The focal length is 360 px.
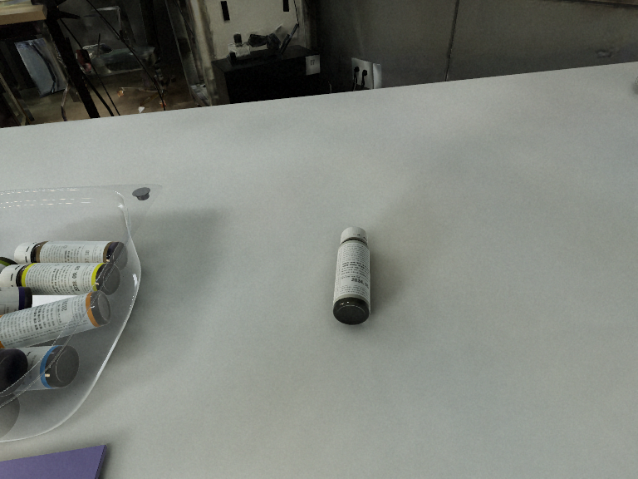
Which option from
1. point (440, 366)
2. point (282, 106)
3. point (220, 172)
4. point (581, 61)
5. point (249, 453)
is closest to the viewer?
point (249, 453)

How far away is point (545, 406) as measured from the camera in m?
0.193

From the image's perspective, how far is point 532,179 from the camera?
363 millimetres

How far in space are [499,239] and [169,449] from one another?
0.272 meters

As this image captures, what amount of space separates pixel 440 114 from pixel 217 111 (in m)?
0.327

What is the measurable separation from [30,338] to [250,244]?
157 millimetres

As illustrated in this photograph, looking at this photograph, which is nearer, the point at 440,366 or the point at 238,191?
the point at 440,366

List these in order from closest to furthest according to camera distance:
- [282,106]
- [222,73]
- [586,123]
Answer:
1. [586,123]
2. [282,106]
3. [222,73]

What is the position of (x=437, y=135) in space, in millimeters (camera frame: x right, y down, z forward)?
(147, -129, 451)

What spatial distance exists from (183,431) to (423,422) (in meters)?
0.127

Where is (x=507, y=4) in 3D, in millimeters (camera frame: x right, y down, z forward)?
(636, -790, 1227)

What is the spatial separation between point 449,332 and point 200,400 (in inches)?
6.13

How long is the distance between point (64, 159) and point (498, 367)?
52.0 centimetres

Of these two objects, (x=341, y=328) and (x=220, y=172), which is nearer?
(x=341, y=328)

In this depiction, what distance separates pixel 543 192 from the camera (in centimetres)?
34.4

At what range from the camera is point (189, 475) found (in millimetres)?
177

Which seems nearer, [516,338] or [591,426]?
[591,426]

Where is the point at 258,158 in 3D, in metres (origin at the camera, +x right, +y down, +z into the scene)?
(-0.071, -0.095, 0.430)

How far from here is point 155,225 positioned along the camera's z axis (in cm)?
33.7

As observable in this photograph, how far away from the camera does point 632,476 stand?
0.548 ft

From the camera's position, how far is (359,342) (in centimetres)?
23.0

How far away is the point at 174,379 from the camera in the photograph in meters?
0.217

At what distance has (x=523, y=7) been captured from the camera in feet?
3.887
